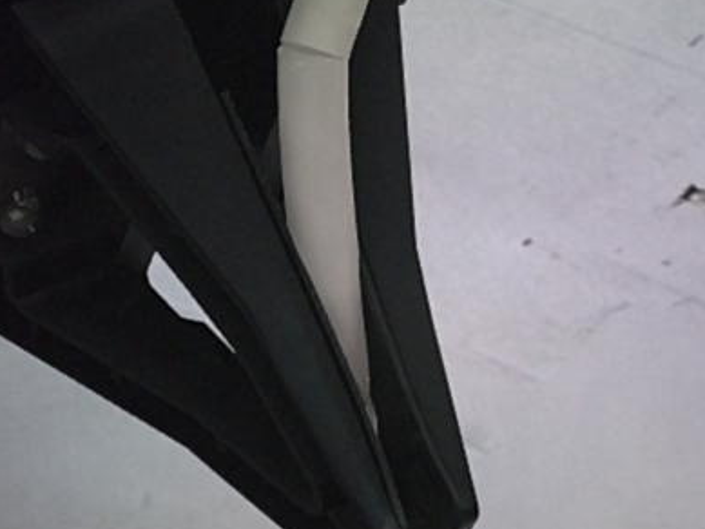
**Is it the surface at (38, 303) or the surface at (459, 392) that's closer to the camera? Reply in plain English.**
The surface at (38, 303) is the nearer one.

**Which is nearer to us in this shot, the surface at (461, 4) or the white power strip cord at (334, 261)? Reply in plain English.**
The white power strip cord at (334, 261), I think.

**Looking at this photo, what's the depth of the surface at (381, 66)? No need to be exact. Reply in plain English.**
Maybe 45 centimeters.

